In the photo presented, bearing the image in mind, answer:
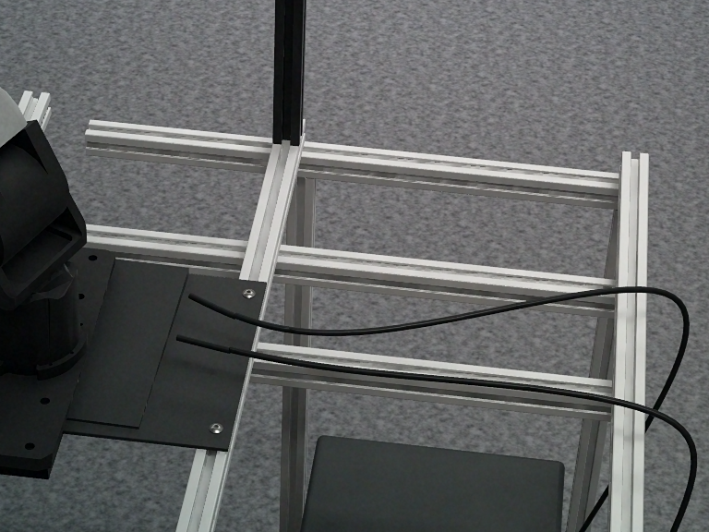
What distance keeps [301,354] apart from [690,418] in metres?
0.971

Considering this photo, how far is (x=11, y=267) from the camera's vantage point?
1281mm

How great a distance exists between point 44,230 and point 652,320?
1219 mm

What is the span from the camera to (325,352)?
55.15 inches

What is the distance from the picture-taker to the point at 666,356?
235.6 centimetres

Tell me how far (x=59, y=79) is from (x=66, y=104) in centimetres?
5.7

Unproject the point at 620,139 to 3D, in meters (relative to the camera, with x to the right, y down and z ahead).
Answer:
(0.338, -0.160, 2.672)

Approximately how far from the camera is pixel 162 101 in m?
2.698

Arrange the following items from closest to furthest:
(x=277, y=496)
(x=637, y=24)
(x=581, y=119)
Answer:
1. (x=277, y=496)
2. (x=581, y=119)
3. (x=637, y=24)

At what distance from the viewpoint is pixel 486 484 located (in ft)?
5.575

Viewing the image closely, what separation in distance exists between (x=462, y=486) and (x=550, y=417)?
589 millimetres

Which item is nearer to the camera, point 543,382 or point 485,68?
point 543,382

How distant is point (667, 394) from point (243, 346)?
1.031 metres

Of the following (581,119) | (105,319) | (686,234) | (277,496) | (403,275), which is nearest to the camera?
(105,319)

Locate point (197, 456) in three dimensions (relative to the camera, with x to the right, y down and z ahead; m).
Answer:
(-0.097, 0.117, 1.292)

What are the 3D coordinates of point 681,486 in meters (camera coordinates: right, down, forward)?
(0.342, 0.230, 2.199)

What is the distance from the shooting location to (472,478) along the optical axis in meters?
1.703

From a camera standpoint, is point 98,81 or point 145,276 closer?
point 145,276

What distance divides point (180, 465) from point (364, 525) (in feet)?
1.863

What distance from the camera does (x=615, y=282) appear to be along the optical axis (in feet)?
4.821

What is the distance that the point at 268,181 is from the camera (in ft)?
4.953

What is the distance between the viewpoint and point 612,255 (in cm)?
159.3
